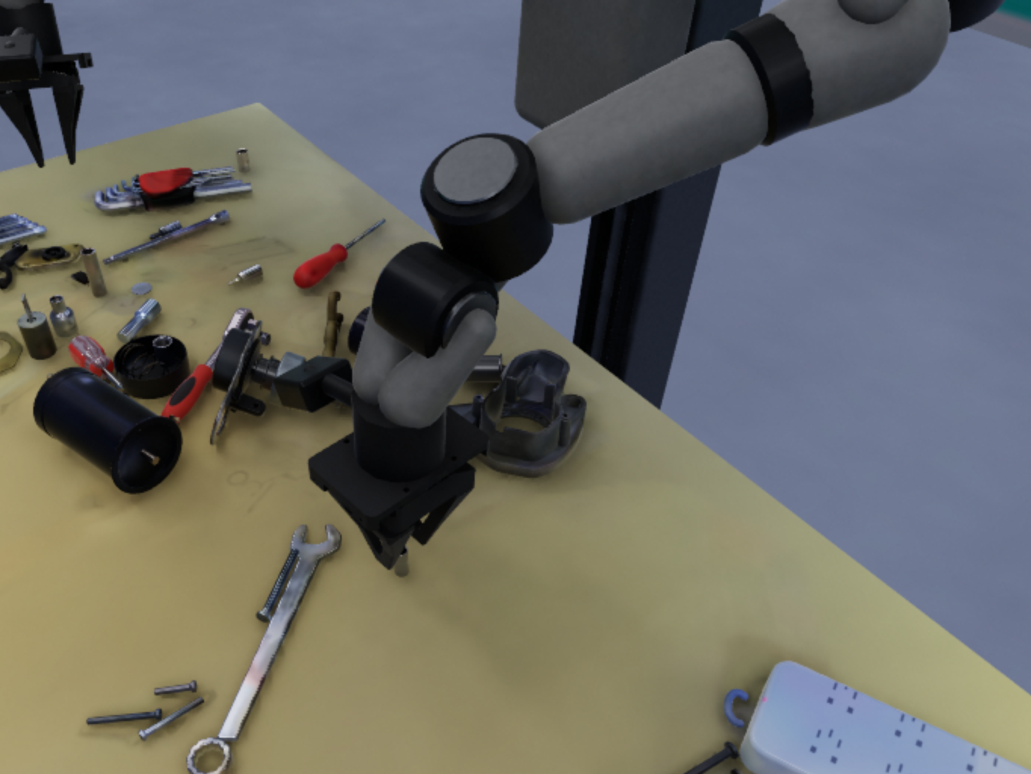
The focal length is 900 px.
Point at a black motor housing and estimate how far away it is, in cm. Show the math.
Pixel: (70, 402)
Endpoints: (36, 393), (173, 467)
Span in the image = sqrt((173 - 36)^2 + (467 - 393)^2) = 156 px
Physical span ≈ 12.4 cm
Depth = focal length * physical span / span in the image = 900 * 12.4 / 156 = 71.5 cm
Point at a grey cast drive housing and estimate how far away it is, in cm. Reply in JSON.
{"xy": [541, 398], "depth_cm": 77.4}
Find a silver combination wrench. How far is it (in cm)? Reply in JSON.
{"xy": [245, 691], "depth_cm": 58.6}
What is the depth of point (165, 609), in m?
0.639
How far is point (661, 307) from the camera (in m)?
1.178
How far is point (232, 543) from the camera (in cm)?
68.2
